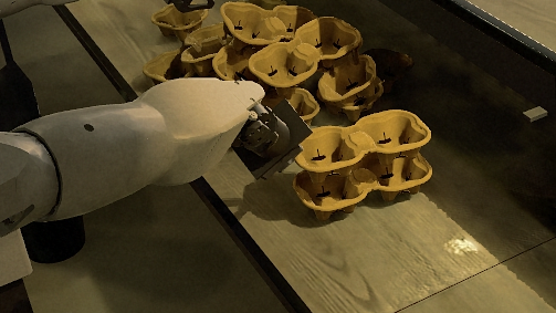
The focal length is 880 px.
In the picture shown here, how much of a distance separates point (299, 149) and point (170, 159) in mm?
301

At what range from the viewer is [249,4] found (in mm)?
1622

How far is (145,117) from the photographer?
0.945 meters

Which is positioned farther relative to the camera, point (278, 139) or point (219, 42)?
point (219, 42)

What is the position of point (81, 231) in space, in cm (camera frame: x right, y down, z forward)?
(-55.4, 21.2, 252.5)

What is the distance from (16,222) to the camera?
845mm

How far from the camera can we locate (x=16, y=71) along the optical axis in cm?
293.6

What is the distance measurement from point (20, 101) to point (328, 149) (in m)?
1.667

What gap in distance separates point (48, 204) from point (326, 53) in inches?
33.99

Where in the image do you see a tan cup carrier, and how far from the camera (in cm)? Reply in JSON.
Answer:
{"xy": [327, 148], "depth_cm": 136.6}

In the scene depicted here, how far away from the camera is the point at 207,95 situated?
1030 mm

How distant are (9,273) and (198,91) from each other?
0.620m

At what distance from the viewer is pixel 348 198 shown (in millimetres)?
1379

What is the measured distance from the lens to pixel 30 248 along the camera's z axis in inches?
97.56

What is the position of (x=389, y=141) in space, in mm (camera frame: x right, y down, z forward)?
(177, -25, 1389)

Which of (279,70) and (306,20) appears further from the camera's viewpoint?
(306,20)

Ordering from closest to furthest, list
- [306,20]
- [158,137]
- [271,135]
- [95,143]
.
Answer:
[95,143]
[158,137]
[271,135]
[306,20]

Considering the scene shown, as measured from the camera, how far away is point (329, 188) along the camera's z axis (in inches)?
55.34
